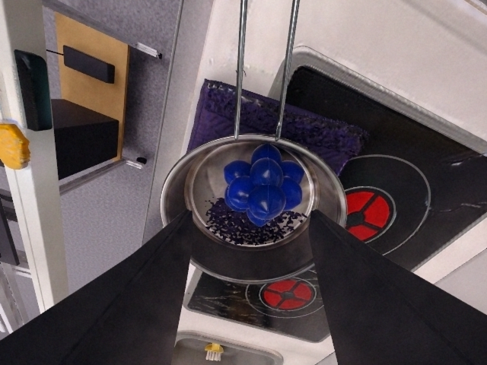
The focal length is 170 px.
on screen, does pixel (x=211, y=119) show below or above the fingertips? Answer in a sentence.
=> Pixel (x=211, y=119) appears above the fingertips in the image.
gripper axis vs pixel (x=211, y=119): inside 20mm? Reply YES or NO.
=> NO
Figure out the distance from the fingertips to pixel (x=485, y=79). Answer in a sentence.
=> The straight-line distance between the gripper tips and pixel (x=485, y=79) is 158mm.
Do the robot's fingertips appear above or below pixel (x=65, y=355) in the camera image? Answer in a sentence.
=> In the camera image, the robot's fingertips are above pixel (x=65, y=355).
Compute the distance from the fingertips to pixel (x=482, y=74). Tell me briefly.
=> Straight-line range from the fingertips to pixel (x=482, y=74): 156mm.
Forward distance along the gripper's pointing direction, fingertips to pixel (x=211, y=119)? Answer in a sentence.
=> Pixel (x=211, y=119) lies ahead of the gripper tips, along the gripper axis, by 43mm.
